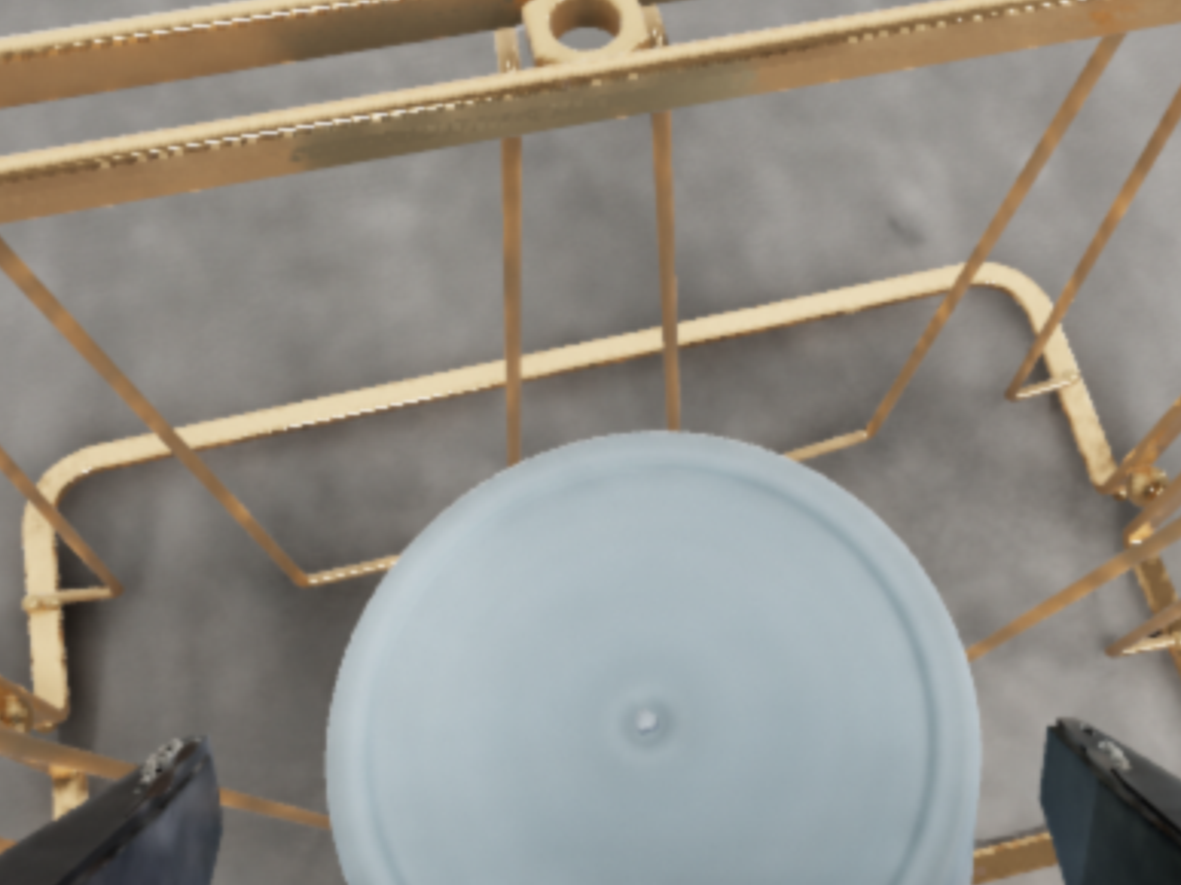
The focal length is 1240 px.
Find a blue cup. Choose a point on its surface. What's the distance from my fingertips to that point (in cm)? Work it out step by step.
Where the fingertips would meet: pixel (635, 784), depth: about 12.6 cm
Blue cup: pixel (663, 788), depth: about 10.6 cm
Ahead = object depth - fingertip depth = 10.6 - 12.6 = -2.0 cm
Right of the fingertips: about 0.3 cm
Down from the fingertips: about -0.5 cm
Distance = sqrt(ahead^2 + right^2 + down^2) = sqrt((-2.0)^2 + 0.3^2 + (-0.5)^2) = 2.1 cm
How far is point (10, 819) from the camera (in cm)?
24.6
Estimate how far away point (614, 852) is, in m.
0.104
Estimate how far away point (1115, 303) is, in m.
0.293
